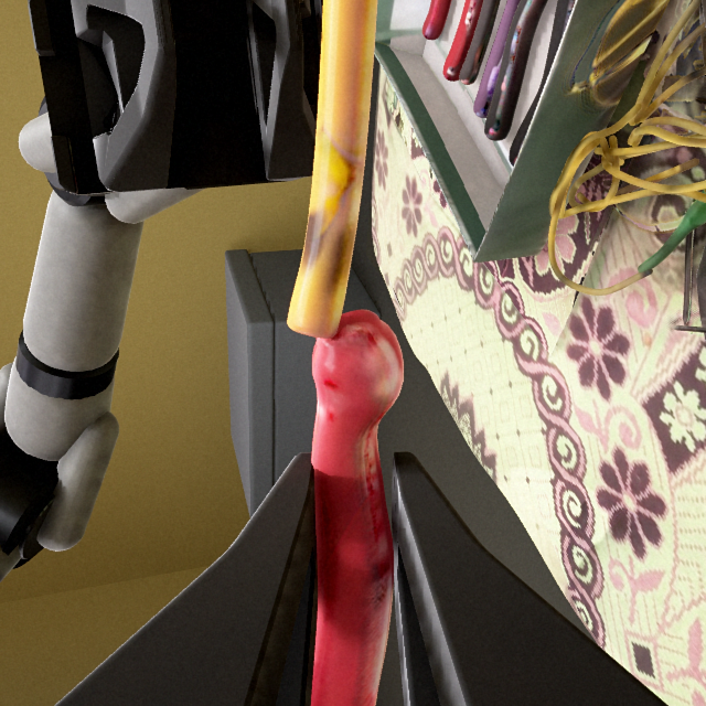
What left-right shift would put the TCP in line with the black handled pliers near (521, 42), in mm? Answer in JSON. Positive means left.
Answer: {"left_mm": -97}
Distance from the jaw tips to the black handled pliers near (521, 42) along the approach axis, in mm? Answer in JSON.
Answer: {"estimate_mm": 351}
